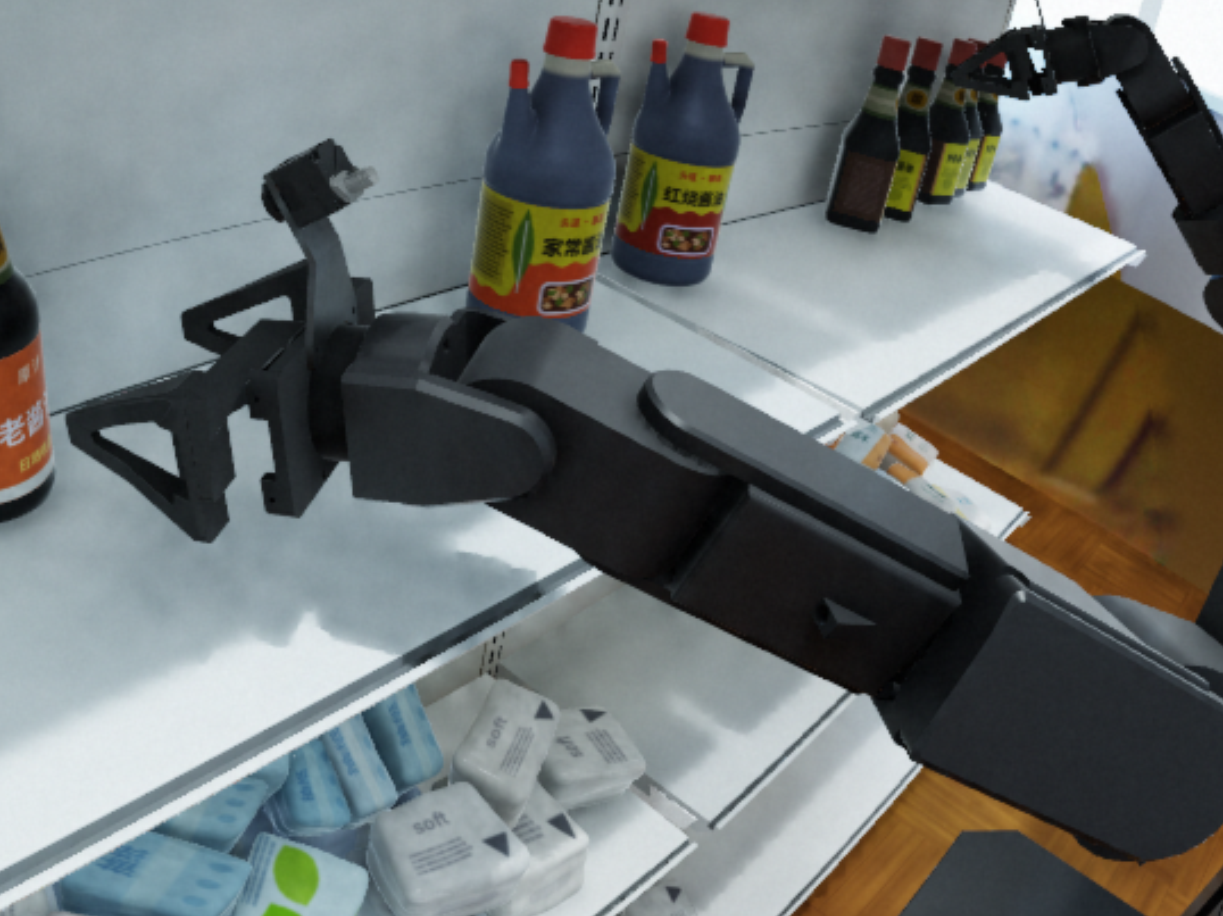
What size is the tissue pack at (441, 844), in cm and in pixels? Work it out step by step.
Actual size ≈ 10.1 cm
Edge pixels: (419, 795), (473, 915)
Apparent size = √((473 − 419)² + (915 − 795)²) = 132 px
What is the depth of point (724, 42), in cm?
79.6
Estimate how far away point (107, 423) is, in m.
0.42
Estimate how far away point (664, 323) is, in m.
0.82
